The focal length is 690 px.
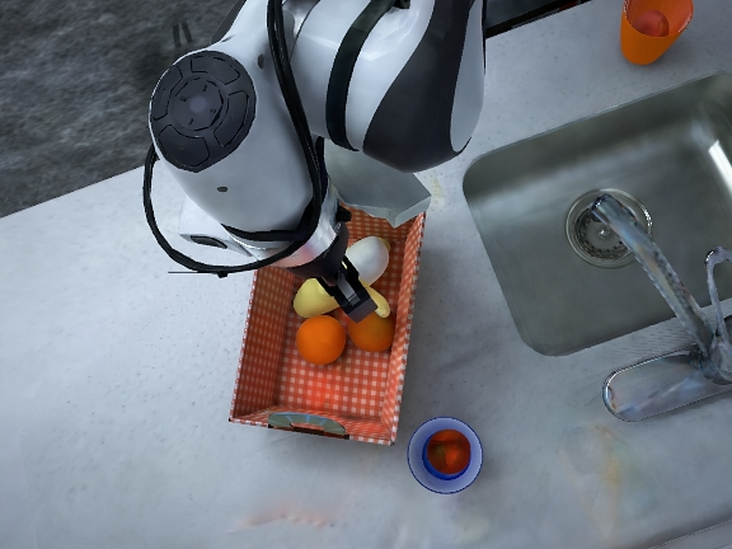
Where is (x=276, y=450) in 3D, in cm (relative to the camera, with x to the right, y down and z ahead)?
(-10.3, 20.2, 79.9)

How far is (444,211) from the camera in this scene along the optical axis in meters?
0.843

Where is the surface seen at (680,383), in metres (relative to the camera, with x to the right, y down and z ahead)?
(0.339, 0.117, 0.739)

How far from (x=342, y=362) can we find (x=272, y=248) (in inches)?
12.70

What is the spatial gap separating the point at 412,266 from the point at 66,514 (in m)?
0.496

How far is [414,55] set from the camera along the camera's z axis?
41.0 centimetres

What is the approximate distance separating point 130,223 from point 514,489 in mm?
573

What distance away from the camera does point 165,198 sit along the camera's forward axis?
2.951 ft

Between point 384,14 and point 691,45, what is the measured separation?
23.21 inches

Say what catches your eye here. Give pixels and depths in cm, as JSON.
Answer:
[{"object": "chrome faucet spout", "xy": [614, 211], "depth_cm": 66.3}, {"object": "orange", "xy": [323, 331], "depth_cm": 78.5}, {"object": "red-orange fruit", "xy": [444, 444], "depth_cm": 71.9}]

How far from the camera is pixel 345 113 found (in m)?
0.437

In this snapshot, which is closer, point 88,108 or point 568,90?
point 568,90

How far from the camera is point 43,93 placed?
79.58 inches

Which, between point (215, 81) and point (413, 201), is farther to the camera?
point (413, 201)

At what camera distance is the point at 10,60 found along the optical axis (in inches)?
81.37

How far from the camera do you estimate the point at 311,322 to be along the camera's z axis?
0.794 metres

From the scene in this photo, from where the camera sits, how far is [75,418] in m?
0.841

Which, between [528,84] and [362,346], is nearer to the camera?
[362,346]
